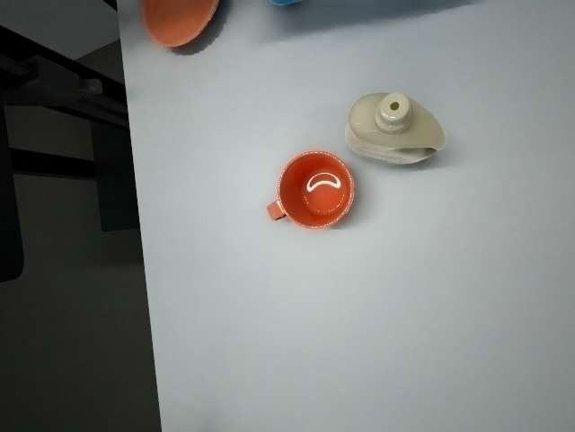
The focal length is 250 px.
the soap bottle near (363, 126)-the orange mug near (321, 193) closer to camera:
the soap bottle
more distant: the spot at (68, 40) or the spot at (208, 175):
the spot at (68, 40)
closer to viewer the spot at (469, 27) vs the spot at (67, 209):
the spot at (469, 27)
true distance the orange mug near (321, 193) to the soap bottle near (363, 126):
0.090 metres
viewer distance to the spot at (86, 346):
1.383 metres
farther target (the spot at (102, 243), the spot at (458, 194)):
the spot at (102, 243)
